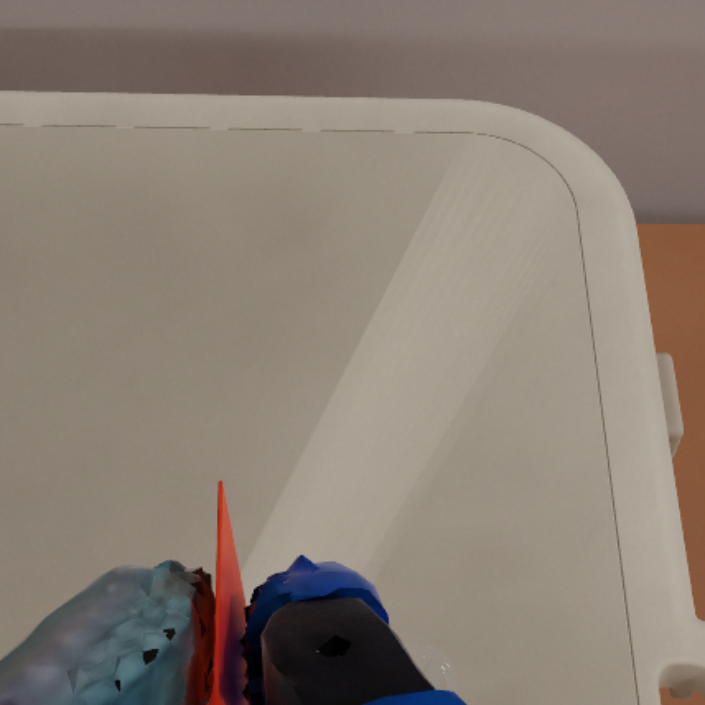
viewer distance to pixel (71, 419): 474 millimeters
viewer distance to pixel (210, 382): 484 millimeters
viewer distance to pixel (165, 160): 539 millimeters
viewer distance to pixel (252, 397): 481 millimeters
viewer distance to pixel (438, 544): 452 millimeters
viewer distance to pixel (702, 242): 828 millimeters
